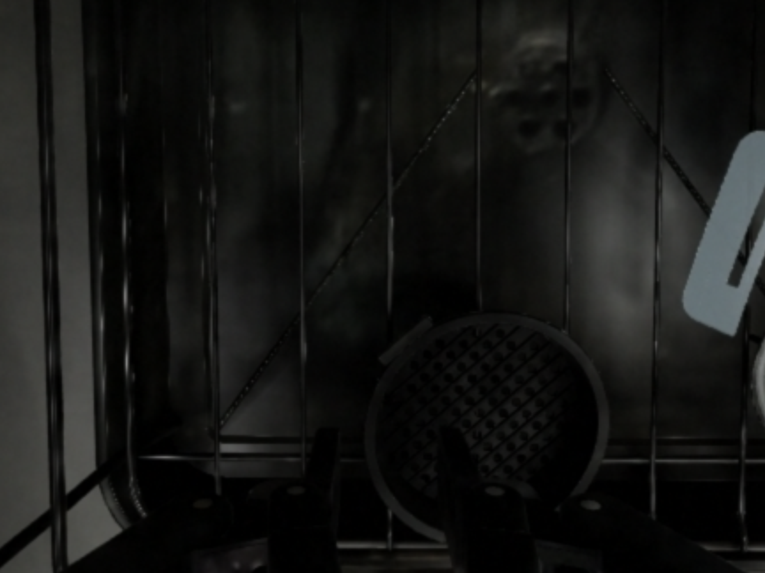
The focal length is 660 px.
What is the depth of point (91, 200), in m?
0.199
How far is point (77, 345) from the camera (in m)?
0.251
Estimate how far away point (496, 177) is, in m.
0.233
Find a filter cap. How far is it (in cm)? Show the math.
Pixel: (386, 437)
Endpoints: (363, 448), (601, 381)
Span in the image = √((601 − 363)² + (448 − 381)²) = 247 px
Real span ≈ 7.0 cm
Depth = focal length × real span ÷ span in the image = 660 × 7.0 ÷ 247 = 18.7 cm
